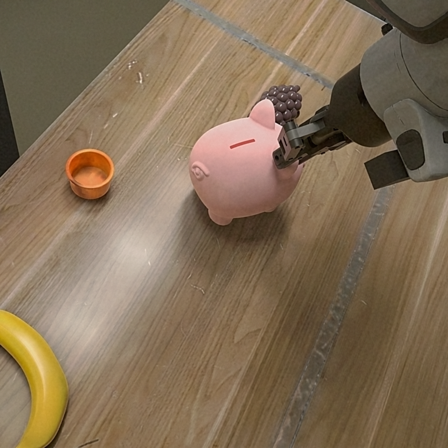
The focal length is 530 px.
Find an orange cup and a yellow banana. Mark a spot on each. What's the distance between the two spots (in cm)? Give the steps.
Orange cup: at (86, 181), depth ≈ 69.8 cm
Yellow banana: at (47, 401), depth ≈ 53.8 cm
Offset in the image plane ≈ 23.9 cm
Depth offset = 69.8 − 53.8 = 16.0 cm
Distance = √(offset in the image plane² + depth offset²) = √(23.9² + 16.0²) = 28.8 cm
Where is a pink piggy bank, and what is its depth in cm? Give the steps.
Location: (237, 174)
Edges: (221, 124), (270, 212)
Size in pixels = √((270 − 221)² + (212 − 124)²) = 101 px
Physical size ≈ 12.5 cm
Depth = focal length × physical size / size in pixels = 530 × 12.5 / 101 = 65.6 cm
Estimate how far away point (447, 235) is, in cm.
79.1
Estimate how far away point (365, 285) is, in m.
0.72
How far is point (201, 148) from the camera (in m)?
0.63
